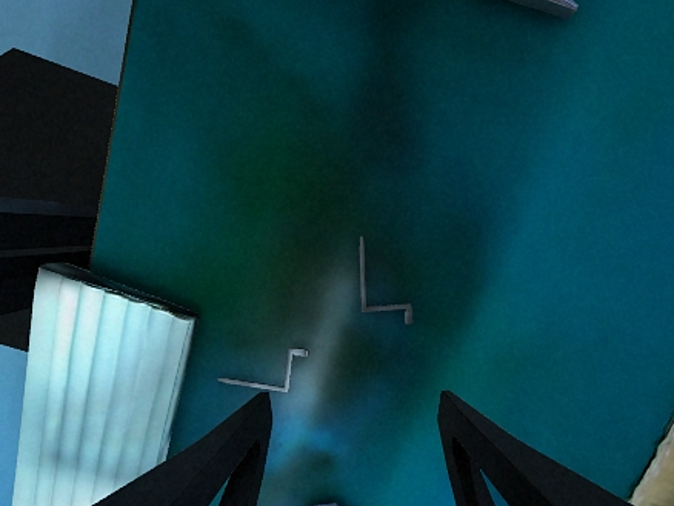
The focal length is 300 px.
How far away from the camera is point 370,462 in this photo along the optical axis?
0.177 metres

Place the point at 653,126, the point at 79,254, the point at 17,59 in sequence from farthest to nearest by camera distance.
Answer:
the point at 17,59 → the point at 79,254 → the point at 653,126

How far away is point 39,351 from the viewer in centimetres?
16.7

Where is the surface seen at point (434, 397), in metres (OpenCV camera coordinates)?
(0.062, 0.092, 0.172)

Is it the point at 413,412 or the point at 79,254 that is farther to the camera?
the point at 79,254

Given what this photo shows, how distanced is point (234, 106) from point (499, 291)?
0.173 meters

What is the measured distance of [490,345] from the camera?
6.64 inches

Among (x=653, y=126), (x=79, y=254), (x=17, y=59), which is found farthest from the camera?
(x=17, y=59)

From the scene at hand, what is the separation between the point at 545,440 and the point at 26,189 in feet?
3.086

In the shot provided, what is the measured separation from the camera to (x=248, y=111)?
0.555 feet

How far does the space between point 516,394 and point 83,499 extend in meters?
0.274

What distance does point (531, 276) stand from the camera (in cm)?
16.5

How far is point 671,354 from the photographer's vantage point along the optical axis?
163 mm

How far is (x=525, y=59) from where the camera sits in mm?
160

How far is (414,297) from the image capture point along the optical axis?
170 millimetres

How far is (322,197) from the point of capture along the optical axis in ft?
0.556

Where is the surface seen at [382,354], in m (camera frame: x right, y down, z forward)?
(0.029, 0.064, 0.172)

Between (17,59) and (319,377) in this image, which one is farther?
(17,59)

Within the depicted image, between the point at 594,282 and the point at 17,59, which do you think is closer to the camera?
the point at 594,282

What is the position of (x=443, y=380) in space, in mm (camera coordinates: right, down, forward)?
(67, 81, 171)

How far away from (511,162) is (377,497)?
0.727 feet

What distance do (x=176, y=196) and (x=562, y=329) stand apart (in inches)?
9.13

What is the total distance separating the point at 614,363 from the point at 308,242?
19.9 centimetres
